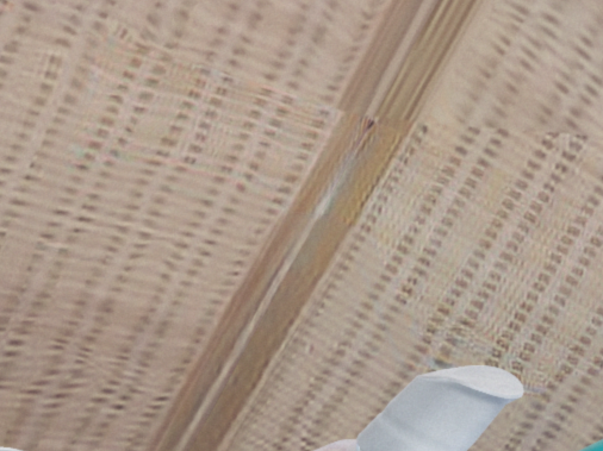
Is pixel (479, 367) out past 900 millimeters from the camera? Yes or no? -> No
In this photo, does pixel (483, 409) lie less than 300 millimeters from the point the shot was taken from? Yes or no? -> No
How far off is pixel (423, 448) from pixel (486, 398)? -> 28 millimeters
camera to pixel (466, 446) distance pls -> 504 millimeters
